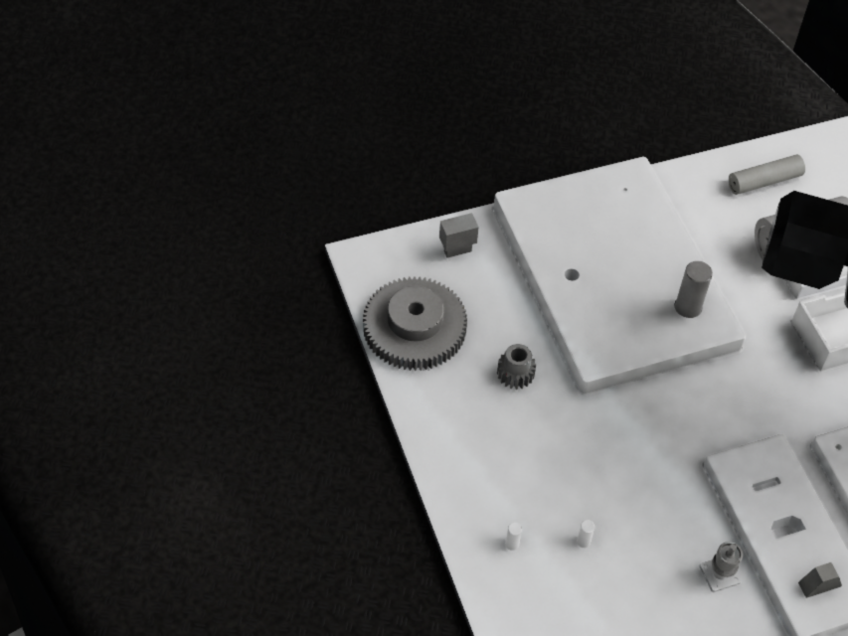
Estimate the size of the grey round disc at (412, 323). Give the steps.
True size: about 6.2 cm
Edges: (363, 323), (466, 323)
Size in the image = 466 - 363 = 103 px
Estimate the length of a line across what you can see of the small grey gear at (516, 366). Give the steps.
True size: about 2.7 cm
Edges: (516, 343), (516, 389)
Size in the image = 389 - 343 = 46 px
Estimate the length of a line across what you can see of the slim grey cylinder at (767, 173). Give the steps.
True size: about 5.1 cm
Edges: (728, 185), (804, 163)
Size in the image = sqrt((804 - 728)^2 + (185 - 163)^2) = 79 px
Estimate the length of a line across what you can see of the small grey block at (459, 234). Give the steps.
True size: about 2.4 cm
Edges: (440, 240), (478, 230)
Size in the image = sqrt((478 - 440)^2 + (240 - 230)^2) = 39 px
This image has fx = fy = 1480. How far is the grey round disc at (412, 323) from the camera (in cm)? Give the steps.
Distance from the camera = focal length * true size / size in the image = 1480 * 6.2 / 103 = 89.1 cm
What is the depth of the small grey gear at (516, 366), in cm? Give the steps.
Distance from the camera = focal length * true size / size in the image = 1480 * 2.7 / 46 = 86.9 cm
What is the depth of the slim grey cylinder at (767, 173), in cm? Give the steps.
Distance from the camera = focal length * true size / size in the image = 1480 * 5.1 / 79 = 95.5 cm
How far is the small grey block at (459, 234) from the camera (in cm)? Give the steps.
Distance from the camera = focal length * true size / size in the image = 1480 * 2.4 / 39 = 91.1 cm
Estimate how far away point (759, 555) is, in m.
0.808
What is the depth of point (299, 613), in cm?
79.3
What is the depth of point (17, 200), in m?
0.945
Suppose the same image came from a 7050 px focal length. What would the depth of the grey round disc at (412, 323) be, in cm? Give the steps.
Distance from the camera = focal length * true size / size in the image = 7050 * 6.2 / 103 = 424.4 cm
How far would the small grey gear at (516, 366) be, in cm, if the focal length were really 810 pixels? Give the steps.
Distance from the camera = focal length * true size / size in the image = 810 * 2.7 / 46 = 47.5 cm
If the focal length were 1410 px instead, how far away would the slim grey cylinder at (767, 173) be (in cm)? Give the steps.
Distance from the camera = focal length * true size / size in the image = 1410 * 5.1 / 79 = 91.0 cm
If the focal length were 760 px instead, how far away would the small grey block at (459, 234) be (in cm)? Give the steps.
Distance from the camera = focal length * true size / size in the image = 760 * 2.4 / 39 = 46.8 cm
